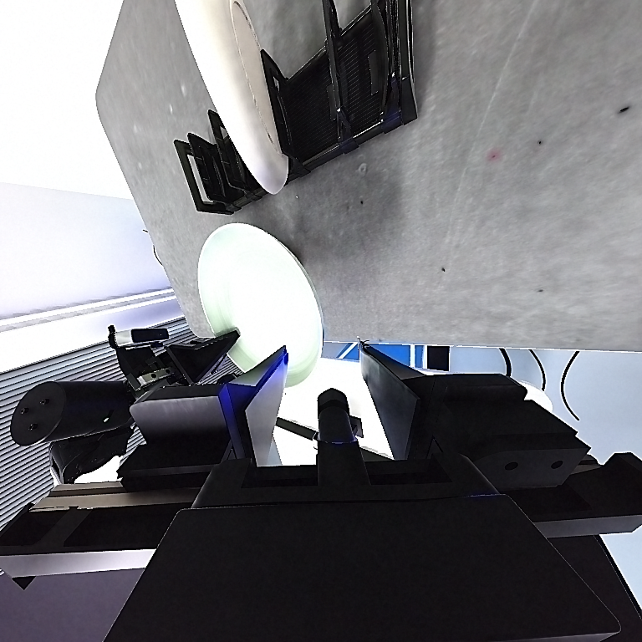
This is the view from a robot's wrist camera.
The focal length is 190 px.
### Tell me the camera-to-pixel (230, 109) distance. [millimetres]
~174 millimetres

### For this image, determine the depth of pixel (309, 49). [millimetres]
~265 millimetres

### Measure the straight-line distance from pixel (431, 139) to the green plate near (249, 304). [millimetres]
~314 millimetres

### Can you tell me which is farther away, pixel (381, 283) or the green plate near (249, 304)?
pixel (381, 283)

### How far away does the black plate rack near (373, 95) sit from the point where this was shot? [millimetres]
~241 millimetres

